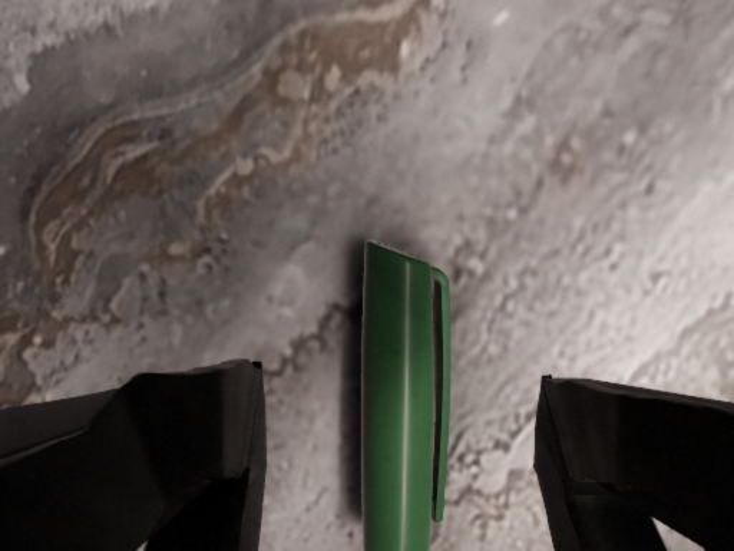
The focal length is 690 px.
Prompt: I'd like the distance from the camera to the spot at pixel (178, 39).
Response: 12.1 cm.

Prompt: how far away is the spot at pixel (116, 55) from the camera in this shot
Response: 12.2 cm.

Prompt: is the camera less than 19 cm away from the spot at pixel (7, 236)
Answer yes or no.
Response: Yes.

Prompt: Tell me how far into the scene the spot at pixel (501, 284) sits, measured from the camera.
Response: 12.9 cm.

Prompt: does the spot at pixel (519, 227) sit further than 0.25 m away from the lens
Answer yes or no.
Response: No.

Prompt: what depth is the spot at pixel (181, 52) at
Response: 12.1 cm.

